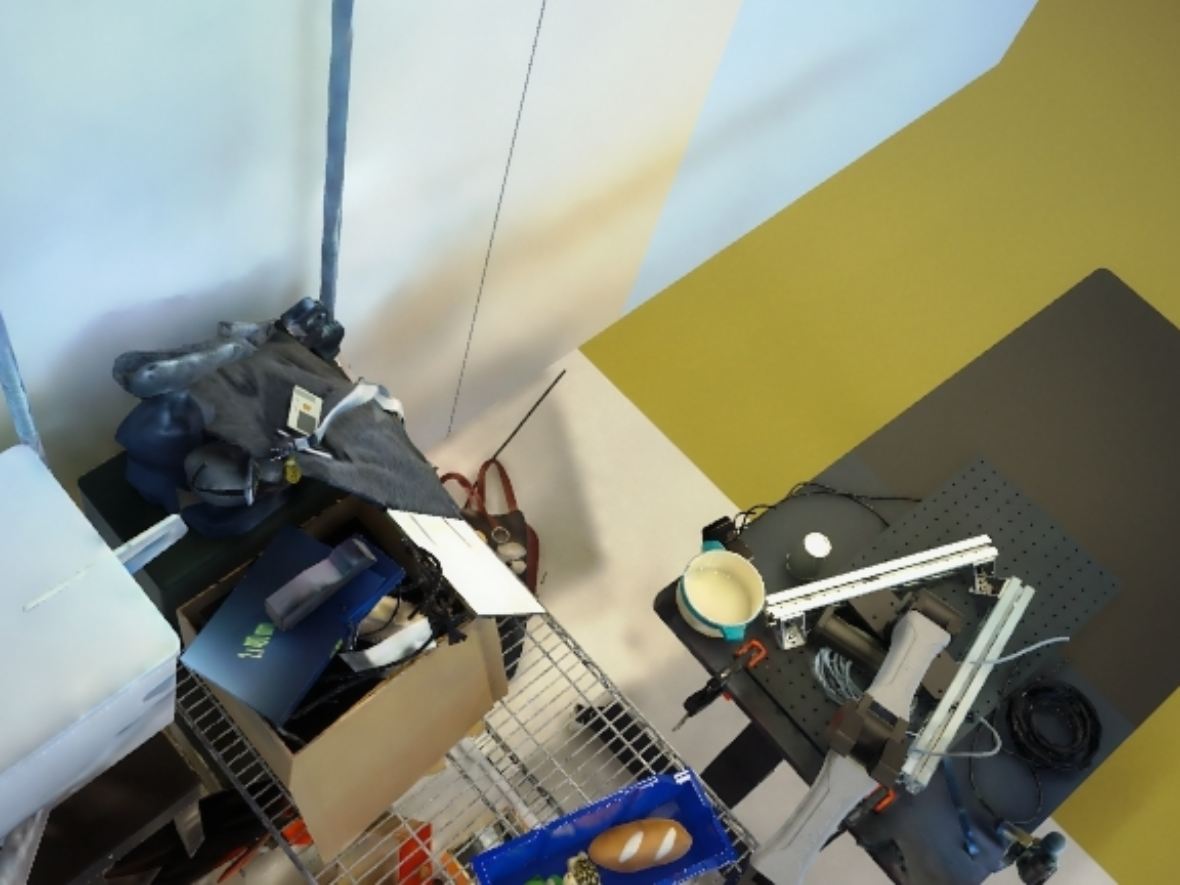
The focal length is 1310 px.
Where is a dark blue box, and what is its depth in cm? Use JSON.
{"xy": [263, 621], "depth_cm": 170.7}
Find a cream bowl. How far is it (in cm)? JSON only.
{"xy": [728, 578], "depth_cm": 205.0}
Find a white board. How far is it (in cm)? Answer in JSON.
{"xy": [500, 599], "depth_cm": 188.4}
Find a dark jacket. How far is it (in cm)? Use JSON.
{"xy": [171, 425], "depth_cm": 168.2}
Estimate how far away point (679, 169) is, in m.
2.779
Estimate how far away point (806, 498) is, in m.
2.146
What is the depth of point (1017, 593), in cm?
205.4
